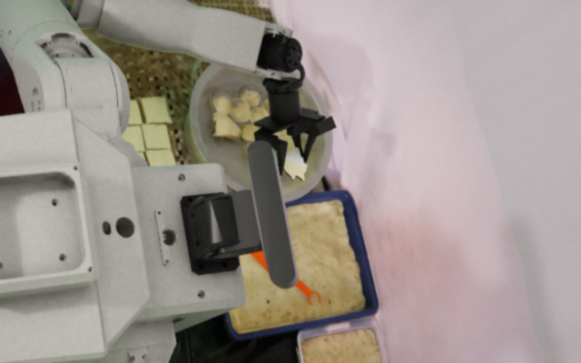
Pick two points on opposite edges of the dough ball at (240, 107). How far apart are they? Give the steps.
Actual span ≈ 5.2 cm
Edge pixels: (240, 98), (240, 122)
Apparent span = 122 - 98 = 24 px
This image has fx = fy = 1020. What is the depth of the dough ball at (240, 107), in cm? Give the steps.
Depth = focal length × actual span / apparent span = 1020 × 5.2 / 24 = 221.0 cm
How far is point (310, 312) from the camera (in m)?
2.091
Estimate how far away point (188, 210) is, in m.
1.224
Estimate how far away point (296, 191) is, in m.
2.023
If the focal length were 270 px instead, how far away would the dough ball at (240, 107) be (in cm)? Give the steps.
Depth = focal length × actual span / apparent span = 270 × 5.2 / 24 = 58.5 cm
